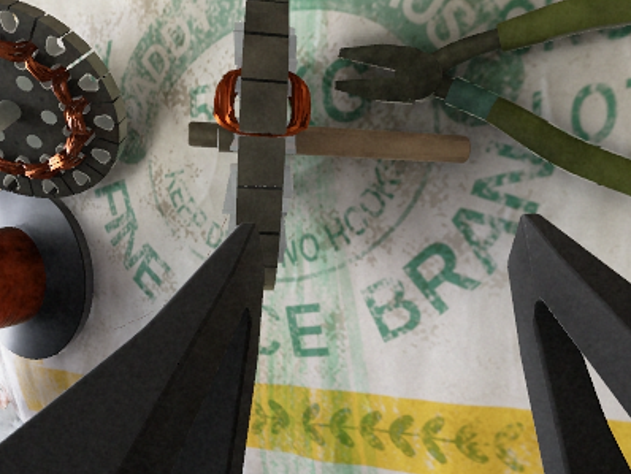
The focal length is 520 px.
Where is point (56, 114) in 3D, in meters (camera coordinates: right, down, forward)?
(-0.148, -0.072, 0.303)

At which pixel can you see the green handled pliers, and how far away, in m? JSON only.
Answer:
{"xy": [595, 165], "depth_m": 0.196}

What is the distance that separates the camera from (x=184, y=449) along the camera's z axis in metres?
0.084

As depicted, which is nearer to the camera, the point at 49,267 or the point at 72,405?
the point at 72,405

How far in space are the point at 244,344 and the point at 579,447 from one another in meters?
0.054

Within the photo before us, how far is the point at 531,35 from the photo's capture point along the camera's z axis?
199 millimetres

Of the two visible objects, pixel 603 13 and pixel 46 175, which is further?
pixel 46 175

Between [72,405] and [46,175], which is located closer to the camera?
[72,405]

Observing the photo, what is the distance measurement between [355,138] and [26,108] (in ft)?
0.672

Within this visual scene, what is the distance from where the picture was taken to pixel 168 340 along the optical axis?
0.063 metres

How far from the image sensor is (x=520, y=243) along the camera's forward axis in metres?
0.090

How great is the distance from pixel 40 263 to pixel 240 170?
25.4 cm

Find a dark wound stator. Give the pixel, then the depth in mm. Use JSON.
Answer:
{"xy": [22, 137], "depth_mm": 316}

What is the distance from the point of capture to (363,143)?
21.4 centimetres

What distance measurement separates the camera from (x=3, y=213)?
0.374 m

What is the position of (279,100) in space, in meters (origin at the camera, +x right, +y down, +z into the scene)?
(-0.010, -0.042, 0.154)

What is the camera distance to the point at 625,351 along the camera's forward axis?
0.189 ft

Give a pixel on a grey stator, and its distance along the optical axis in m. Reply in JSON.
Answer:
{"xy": [249, 186], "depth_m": 0.161}

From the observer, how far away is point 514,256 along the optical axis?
0.094m

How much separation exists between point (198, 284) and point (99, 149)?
273 mm
